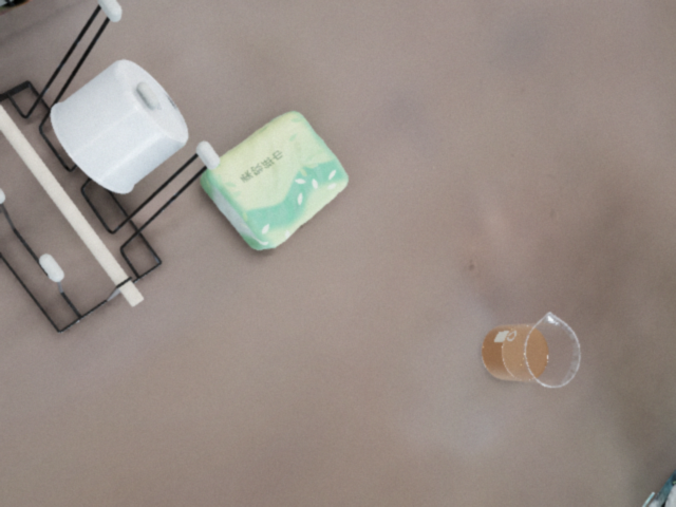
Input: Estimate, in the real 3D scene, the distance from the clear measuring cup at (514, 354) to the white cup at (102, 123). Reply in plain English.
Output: About 50.8 cm, straight-line.
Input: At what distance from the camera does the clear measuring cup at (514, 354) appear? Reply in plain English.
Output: About 78.2 cm from the camera.
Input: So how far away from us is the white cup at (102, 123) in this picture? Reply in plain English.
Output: Its depth is about 55.0 cm.
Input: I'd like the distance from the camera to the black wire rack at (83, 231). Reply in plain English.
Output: Approximately 52.9 cm.
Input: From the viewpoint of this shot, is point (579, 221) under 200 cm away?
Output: Yes.
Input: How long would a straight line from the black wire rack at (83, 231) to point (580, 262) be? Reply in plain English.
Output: I get 66.1 cm.
